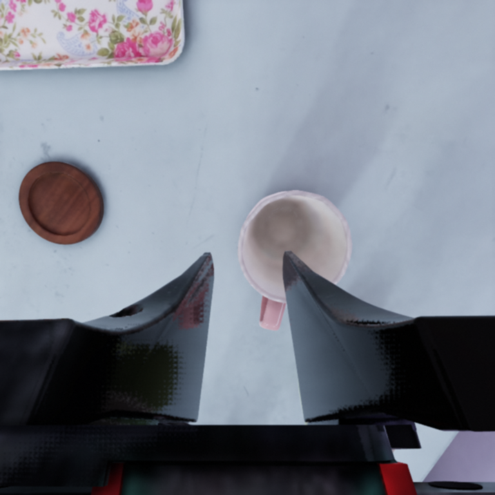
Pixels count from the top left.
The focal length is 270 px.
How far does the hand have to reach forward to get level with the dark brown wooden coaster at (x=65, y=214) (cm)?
about 12.2 cm
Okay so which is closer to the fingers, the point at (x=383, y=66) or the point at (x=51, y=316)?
the point at (x=383, y=66)
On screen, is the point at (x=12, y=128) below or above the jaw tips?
above
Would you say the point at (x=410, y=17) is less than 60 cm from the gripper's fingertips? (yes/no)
yes
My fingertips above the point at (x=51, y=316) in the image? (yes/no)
yes
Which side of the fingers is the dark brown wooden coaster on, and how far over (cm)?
left by 20.2 cm
